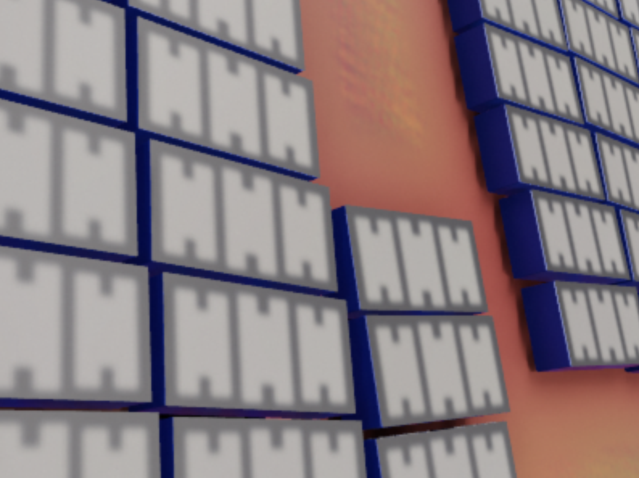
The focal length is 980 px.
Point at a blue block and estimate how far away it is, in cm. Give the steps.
Pixel: (4, 319)
Edges: (0, 407), (4, 246)
Span in pixels = sqrt((4 - 0)**2 + (407 - 246)**2) = 161 px
Actual span ~ 2.1 cm
Distance from the camera = focal length * actual span / span in pixels = 980 * 2.1 / 161 = 12.8 cm
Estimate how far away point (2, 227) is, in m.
0.134
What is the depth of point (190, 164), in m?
0.162
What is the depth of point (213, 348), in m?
0.153
